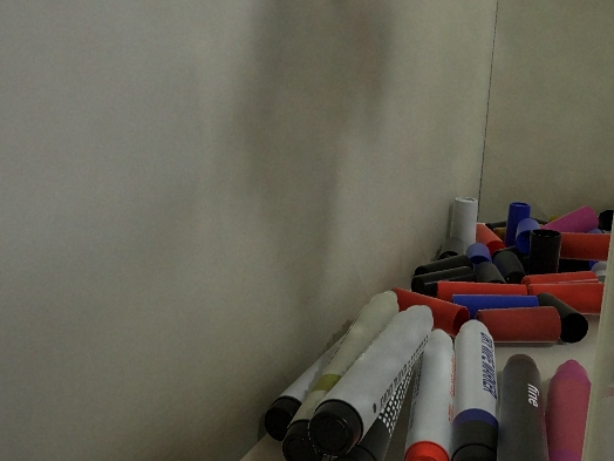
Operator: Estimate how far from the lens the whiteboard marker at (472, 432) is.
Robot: 0.290 m
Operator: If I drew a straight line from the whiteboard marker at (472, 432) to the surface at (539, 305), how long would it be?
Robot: 0.165 m
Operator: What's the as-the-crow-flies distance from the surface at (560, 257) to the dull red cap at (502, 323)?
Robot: 0.114 m
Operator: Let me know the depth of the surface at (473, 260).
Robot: 0.537 m
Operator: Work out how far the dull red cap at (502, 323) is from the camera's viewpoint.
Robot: 0.406 m
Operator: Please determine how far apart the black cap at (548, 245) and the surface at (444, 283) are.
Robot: 0.073 m
